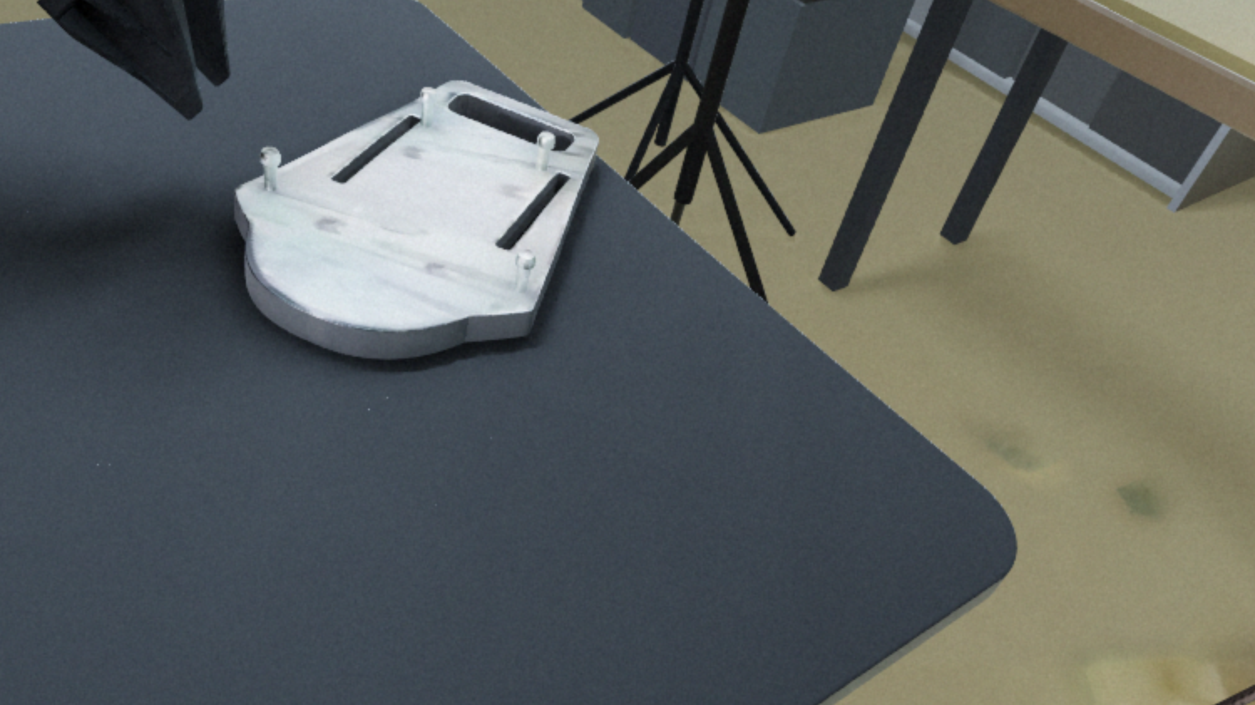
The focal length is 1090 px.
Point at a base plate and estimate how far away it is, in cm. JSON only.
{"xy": [322, 252], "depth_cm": 60.2}
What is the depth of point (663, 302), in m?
0.665
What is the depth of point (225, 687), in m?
0.434
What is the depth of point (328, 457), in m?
0.527
